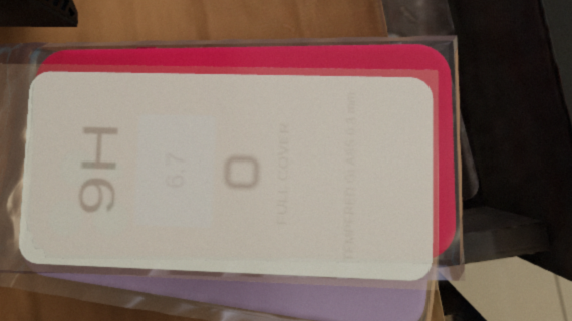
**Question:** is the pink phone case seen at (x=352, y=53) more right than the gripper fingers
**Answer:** Yep

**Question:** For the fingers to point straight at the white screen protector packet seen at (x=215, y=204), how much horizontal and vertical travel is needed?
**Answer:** 1.7 in to the right / 0.5 in down

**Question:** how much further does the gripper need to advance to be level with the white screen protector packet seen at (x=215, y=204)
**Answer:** 2.0 in

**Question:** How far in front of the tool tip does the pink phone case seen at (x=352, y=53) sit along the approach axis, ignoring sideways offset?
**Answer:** 2.0 in

